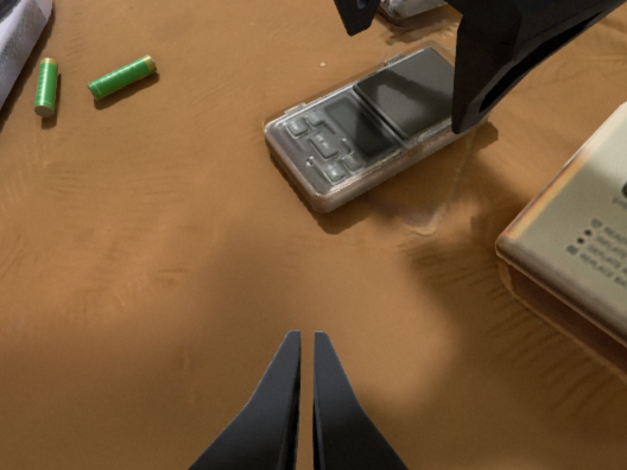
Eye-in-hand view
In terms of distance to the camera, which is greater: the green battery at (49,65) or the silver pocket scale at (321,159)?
The green battery
